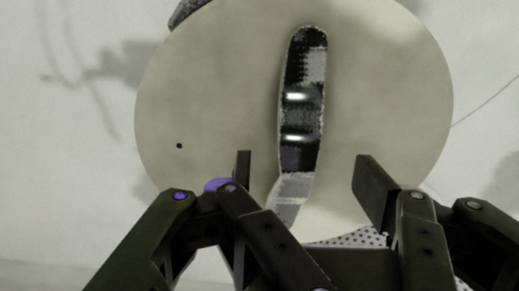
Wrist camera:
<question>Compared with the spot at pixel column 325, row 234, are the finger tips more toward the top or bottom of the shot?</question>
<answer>top</answer>
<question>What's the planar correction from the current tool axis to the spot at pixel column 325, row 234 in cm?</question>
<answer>right by 3.4 and down by 9.1</answer>
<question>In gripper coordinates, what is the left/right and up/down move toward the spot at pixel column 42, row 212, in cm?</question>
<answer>left by 29.9 and down by 17.2</answer>
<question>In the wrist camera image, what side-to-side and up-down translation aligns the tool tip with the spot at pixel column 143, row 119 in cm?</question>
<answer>left by 9.4 and up by 1.4</answer>
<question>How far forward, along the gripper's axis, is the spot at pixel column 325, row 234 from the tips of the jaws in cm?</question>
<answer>5.3</answer>
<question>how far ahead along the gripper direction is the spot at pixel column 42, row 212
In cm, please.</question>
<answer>18.9</answer>
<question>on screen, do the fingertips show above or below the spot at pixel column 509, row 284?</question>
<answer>above</answer>
